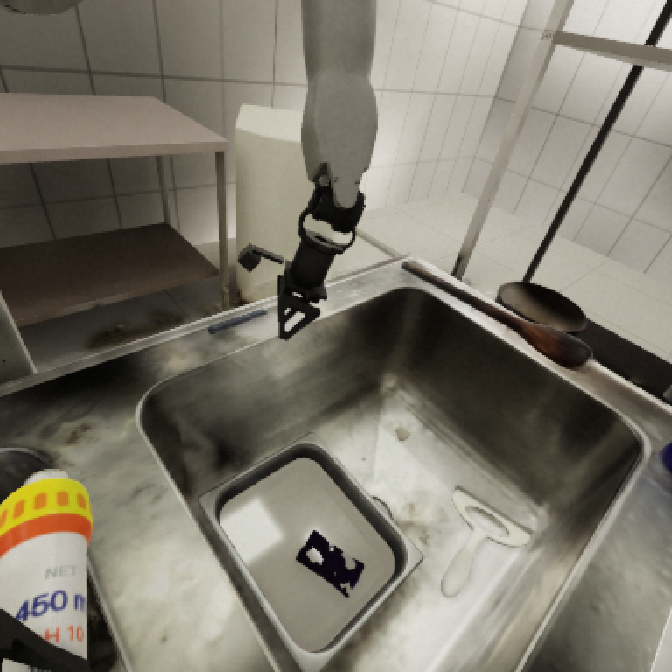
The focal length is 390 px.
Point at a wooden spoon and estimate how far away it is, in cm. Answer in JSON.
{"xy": [541, 335], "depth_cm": 78.2}
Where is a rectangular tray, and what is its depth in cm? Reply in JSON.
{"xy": [268, 525], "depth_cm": 71.4}
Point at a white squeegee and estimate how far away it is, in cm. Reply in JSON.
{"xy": [454, 573], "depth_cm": 71.5}
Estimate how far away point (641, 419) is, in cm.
67.4
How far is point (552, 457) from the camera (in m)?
0.79
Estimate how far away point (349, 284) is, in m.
0.86
